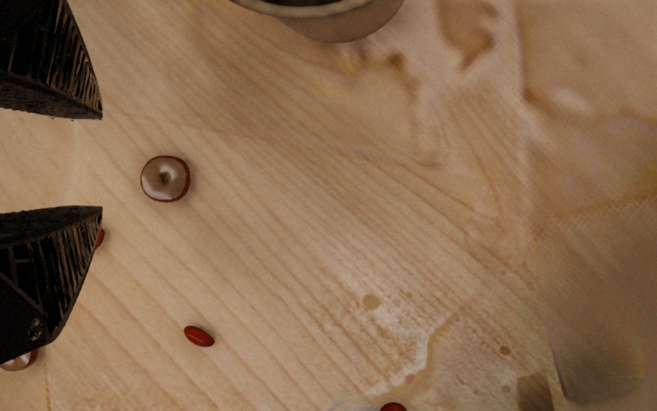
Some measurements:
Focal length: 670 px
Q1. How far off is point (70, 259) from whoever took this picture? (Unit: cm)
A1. ~16.3 cm

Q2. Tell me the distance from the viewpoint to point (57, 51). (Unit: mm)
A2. ~153 mm

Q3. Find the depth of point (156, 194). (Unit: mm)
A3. ~239 mm

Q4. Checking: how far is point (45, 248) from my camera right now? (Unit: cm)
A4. ~15.0 cm

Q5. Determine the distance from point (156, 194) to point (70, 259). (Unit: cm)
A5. ~7.8 cm

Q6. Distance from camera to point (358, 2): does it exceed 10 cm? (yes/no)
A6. Yes

